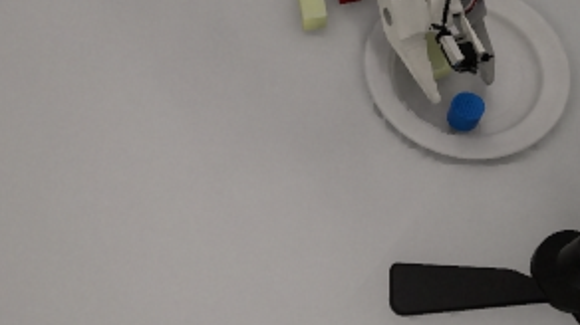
Query: How far off is the blue cylinder near (463, 117) from whoever took this picture? Reply in plain English.
Result: 55.1 cm, roughly.
Query: For this image, determine the depth of pixel (573, 179). Reply in plain English.
Result: 55.5 cm from the camera.
Query: How far away does pixel (269, 201) sit from the point where this was shot? Reply in plain English.
Result: 55.4 cm.
Query: Distance of pixel (314, 286) from camera < 83 cm?
Result: yep
Query: How far apart are pixel (573, 179) and the blue cylinder near (463, 117) in real space, point to point? Reply in plain English.
Result: Around 9.9 cm.
Query: If I'm looking through this camera, how far away is pixel (249, 276)? Reply in plain English.
Result: Somewhere near 53.1 cm.
